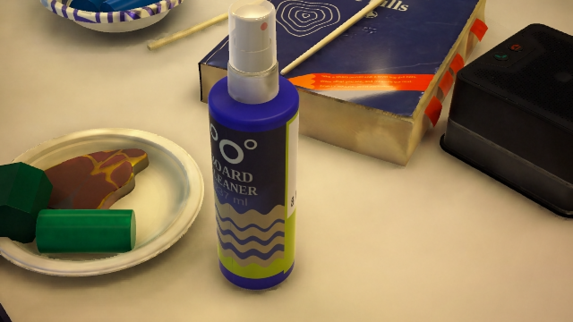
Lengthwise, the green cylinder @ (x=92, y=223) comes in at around 63 millimetres.
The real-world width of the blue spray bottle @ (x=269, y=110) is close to 49 millimetres.
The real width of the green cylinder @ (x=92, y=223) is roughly 29 millimetres.
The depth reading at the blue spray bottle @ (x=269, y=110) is 404 millimetres.
